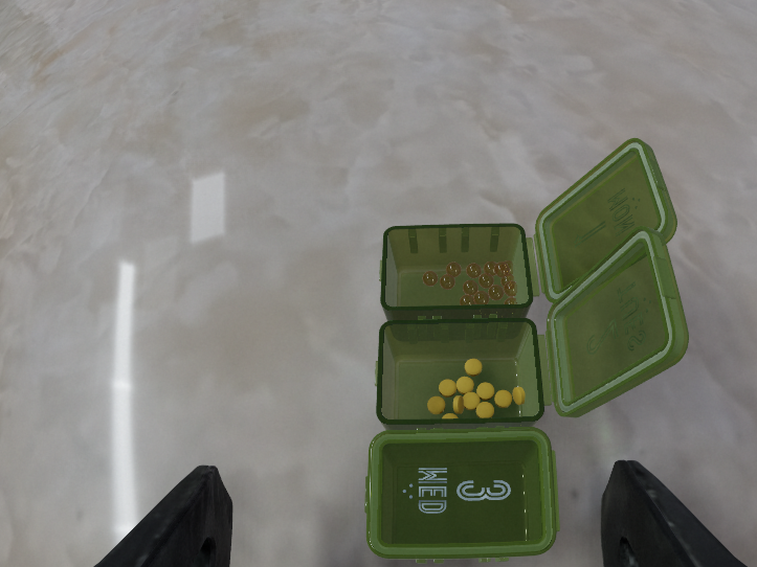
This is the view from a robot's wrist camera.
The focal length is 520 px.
Input: whats the distance to the spot at pixel (342,279) from the gripper fingers
Round it.
Output: About 0.08 m
Input: how far left or right do the fingers have to go to be in line with the spot at pixel (718,194)
Round it.
Output: Right: 0.12 m
Input: remaining gripper advance to the spot at pixel (718,194)? Round it.
Output: About 0.11 m
